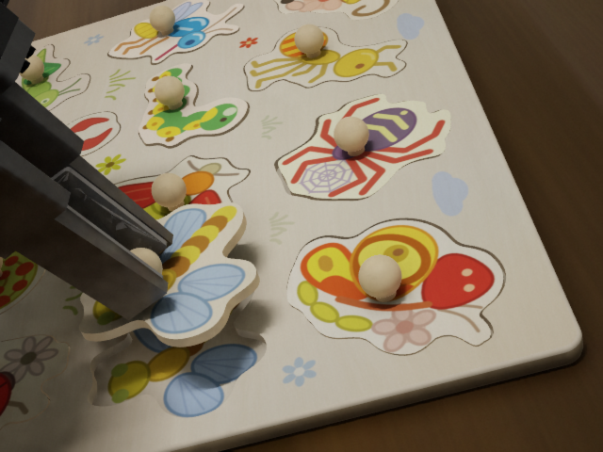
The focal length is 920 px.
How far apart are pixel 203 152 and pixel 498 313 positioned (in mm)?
151

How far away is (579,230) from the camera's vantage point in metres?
0.282

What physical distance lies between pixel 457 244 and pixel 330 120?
0.091 m

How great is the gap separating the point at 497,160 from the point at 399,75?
7.3 cm

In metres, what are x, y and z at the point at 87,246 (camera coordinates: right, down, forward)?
(-0.057, 0.005, 0.247)

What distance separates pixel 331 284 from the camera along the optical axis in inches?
11.12

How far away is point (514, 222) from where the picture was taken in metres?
0.282

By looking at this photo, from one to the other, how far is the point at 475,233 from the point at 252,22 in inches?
7.81

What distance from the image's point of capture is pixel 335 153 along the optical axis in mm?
335

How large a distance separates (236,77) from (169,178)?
0.087 metres

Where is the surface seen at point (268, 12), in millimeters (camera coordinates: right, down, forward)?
(-16, -102, 440)

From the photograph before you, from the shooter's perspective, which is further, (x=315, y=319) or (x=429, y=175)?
(x=429, y=175)

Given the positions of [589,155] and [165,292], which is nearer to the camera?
[165,292]

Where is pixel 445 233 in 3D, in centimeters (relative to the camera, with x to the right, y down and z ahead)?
(4.5, 0.2, 28.9)

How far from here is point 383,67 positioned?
1.220ft

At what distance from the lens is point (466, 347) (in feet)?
0.819

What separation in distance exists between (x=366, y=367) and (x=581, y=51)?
0.171 meters

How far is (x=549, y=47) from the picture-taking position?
1.189 ft

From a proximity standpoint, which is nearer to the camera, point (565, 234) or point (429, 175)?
point (565, 234)

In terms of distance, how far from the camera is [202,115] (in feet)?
1.255

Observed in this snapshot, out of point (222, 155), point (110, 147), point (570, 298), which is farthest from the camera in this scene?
point (110, 147)

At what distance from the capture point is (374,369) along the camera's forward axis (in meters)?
0.253

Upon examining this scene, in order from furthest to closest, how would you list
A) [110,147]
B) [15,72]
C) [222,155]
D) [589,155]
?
1. [110,147]
2. [222,155]
3. [589,155]
4. [15,72]
